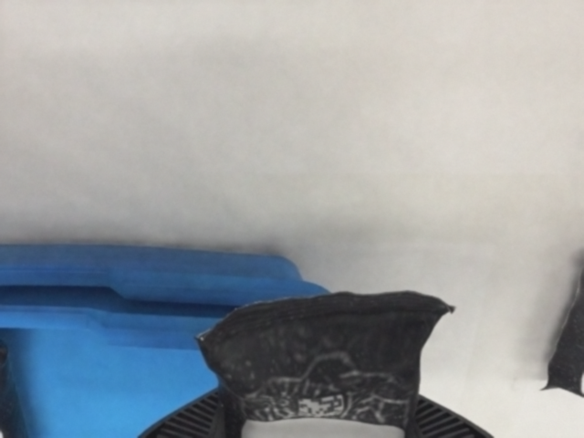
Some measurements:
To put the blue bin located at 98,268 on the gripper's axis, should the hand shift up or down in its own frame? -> up
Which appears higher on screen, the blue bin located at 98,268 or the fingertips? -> the blue bin located at 98,268
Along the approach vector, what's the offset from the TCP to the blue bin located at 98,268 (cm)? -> ~6.9cm
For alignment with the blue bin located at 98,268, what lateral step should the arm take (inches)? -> 4.3in to the left
